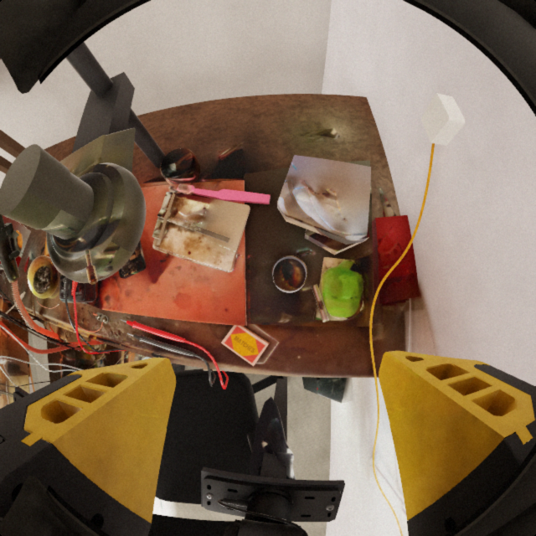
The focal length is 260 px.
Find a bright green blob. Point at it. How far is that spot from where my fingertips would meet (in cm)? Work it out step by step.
Where the fingertips would meet: pixel (274, 370), depth ≈ 9.1 cm
Bright green blob: pixel (338, 306), depth ≈ 30.3 cm
Forward = object depth - fingertip depth = 30.3 - 9.1 = 21.2 cm
Right of the fingertips ≈ 8.3 cm
Down from the fingertips ≈ 0.8 cm
Distance = √(forward² + right² + down²) = √(21.2² + 8.3² + 0.8²) = 22.8 cm
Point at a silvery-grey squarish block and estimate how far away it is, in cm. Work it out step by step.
Position in the image: (327, 188)
Edges: (280, 192), (369, 207)
Size in pixels = √((369 - 280)² + (207 - 192)²) = 90 px
True size ≈ 11.2 cm
Depth = focal length · true size / size in pixels = 260 · 11.2 / 90 = 32.4 cm
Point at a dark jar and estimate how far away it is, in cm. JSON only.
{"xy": [173, 162], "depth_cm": 34.9}
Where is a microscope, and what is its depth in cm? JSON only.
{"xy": [86, 241], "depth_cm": 15.3}
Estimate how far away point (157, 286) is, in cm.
33.2
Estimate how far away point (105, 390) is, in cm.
5.8
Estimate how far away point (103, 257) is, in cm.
15.9
